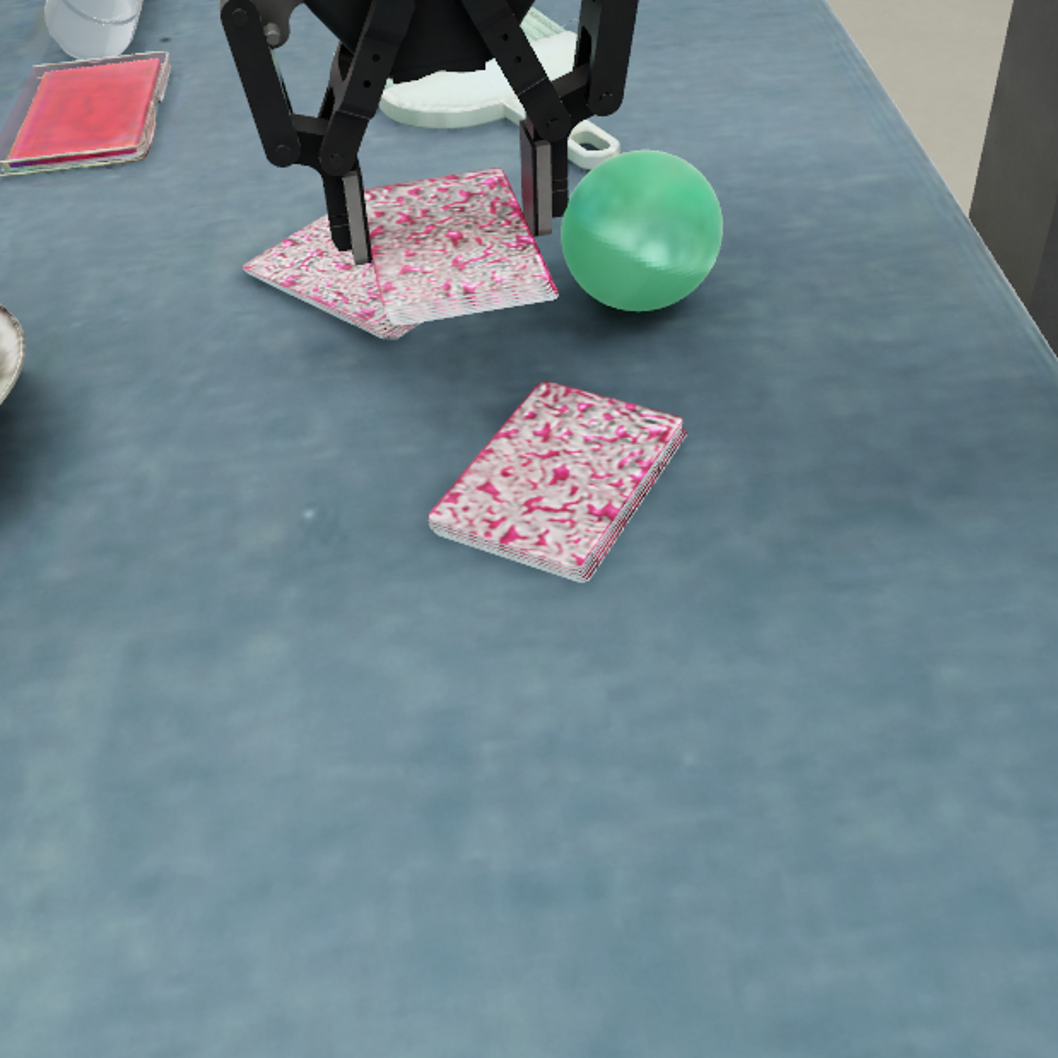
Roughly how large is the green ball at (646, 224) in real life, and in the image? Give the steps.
Actual size ~ 6.2 cm
Endpoints: (583, 288), (699, 172)
Apparent size = sqrt((699 - 583)**2 + (288 - 172)**2) = 164 px
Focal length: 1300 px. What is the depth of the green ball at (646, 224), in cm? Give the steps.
Distance = focal length * actual size / apparent size = 1300 * 6.2 / 164 = 49.1 cm
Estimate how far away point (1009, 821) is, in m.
0.34
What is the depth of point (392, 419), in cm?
50.5
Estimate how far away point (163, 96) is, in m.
0.76
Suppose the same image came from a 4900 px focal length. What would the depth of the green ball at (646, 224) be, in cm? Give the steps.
Distance = focal length * actual size / apparent size = 4900 * 6.2 / 164 = 185.2 cm
